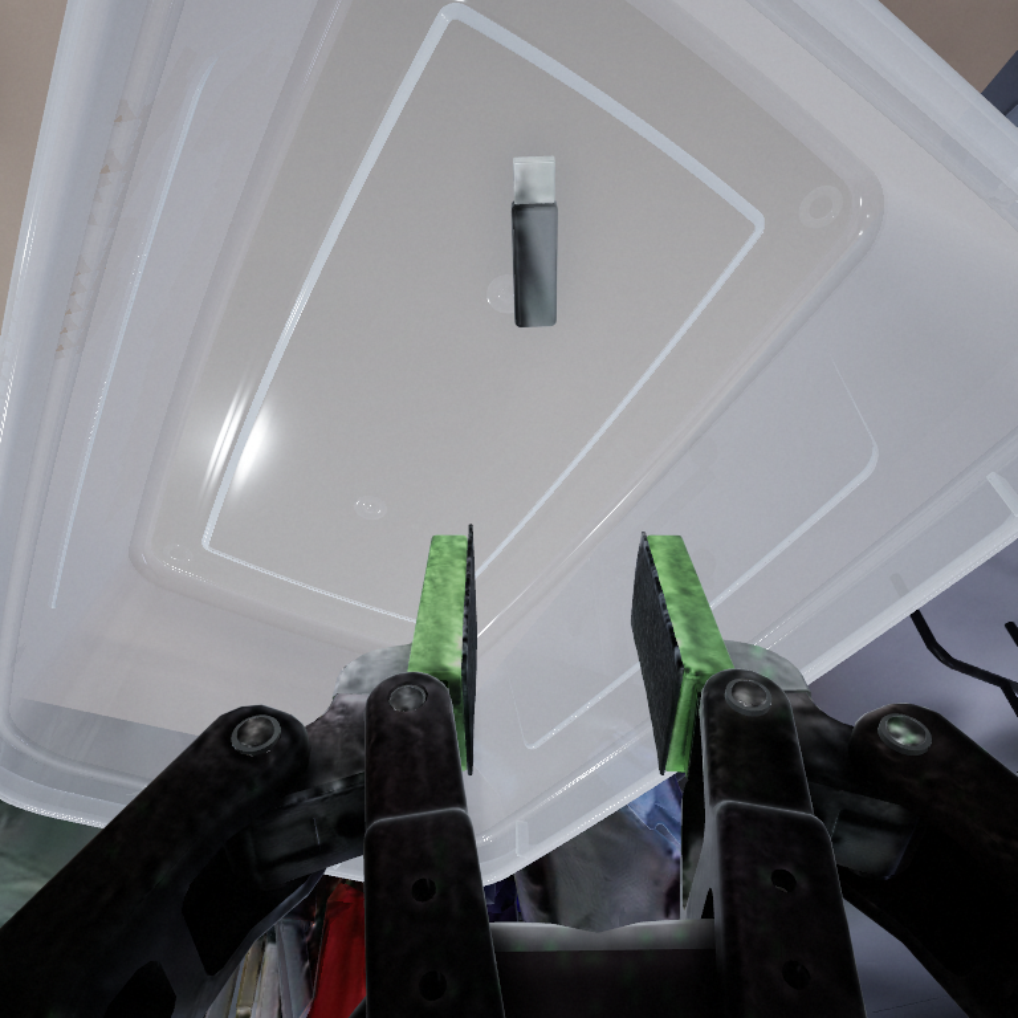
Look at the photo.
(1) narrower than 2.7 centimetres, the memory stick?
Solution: yes
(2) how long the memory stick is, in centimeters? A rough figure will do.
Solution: approx. 5 centimetres
